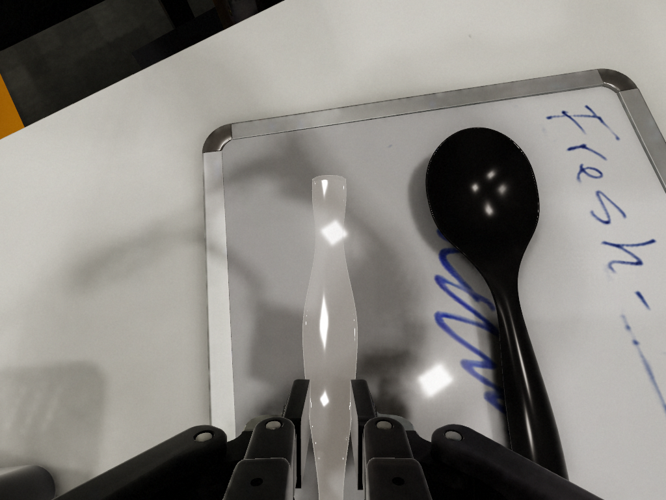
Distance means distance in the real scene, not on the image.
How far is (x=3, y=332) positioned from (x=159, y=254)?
98 millimetres

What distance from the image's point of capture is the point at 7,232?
21.0 centimetres

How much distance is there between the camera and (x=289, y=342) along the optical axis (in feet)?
0.57

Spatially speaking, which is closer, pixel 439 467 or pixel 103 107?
pixel 439 467

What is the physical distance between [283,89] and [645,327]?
0.26 meters

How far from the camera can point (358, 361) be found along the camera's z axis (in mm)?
169

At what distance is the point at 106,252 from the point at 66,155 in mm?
83

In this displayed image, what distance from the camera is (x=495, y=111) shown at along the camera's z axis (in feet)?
0.69

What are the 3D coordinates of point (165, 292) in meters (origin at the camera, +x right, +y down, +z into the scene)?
(-0.100, 0.026, 0.195)

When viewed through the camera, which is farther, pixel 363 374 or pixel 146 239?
pixel 146 239

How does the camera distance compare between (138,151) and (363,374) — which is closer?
(363,374)

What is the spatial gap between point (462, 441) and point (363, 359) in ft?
0.28

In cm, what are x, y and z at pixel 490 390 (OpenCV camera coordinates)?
(7.9, 7.0, 16.3)

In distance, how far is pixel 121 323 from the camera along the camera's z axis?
191mm

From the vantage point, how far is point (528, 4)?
0.821ft

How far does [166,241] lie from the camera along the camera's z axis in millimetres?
204

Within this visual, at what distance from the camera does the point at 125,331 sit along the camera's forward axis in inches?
7.44
